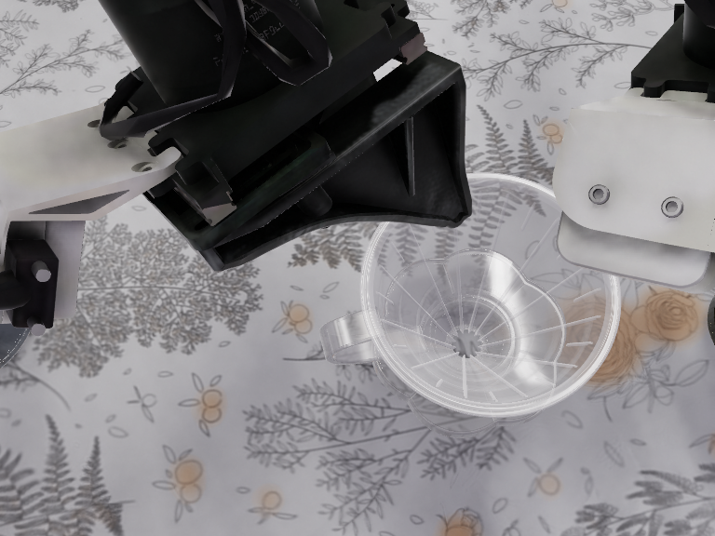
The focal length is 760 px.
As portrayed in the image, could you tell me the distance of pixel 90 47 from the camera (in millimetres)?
465

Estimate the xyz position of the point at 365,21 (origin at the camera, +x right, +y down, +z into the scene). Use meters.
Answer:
(0.002, -0.074, 0.230)

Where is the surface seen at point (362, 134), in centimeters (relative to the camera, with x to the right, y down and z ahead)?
(0.2, -4.1, 23.3)

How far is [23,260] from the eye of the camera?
0.679ft

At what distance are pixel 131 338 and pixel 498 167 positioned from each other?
22.0 cm

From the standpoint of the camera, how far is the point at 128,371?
38.9 centimetres

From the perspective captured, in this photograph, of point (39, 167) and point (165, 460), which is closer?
point (39, 167)

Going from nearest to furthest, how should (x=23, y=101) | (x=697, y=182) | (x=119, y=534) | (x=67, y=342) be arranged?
1. (x=697, y=182)
2. (x=119, y=534)
3. (x=67, y=342)
4. (x=23, y=101)

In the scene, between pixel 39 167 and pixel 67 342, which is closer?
pixel 39 167

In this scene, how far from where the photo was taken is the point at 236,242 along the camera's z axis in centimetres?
23.3

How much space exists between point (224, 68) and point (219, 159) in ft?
0.11

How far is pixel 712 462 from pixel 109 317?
31.1 centimetres

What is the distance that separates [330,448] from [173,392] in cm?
8.5

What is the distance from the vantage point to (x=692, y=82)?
9.56 inches

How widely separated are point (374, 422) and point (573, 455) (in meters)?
0.10

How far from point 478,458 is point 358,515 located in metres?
0.06

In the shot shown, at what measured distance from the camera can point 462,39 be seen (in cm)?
46.2

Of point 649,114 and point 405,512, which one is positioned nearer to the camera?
point 649,114

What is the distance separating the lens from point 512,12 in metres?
0.47

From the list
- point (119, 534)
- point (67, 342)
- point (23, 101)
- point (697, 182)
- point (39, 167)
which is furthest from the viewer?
point (23, 101)

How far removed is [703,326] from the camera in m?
0.39

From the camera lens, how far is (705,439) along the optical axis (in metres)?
0.37

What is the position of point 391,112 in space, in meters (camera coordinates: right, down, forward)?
(0.011, -0.048, 0.235)
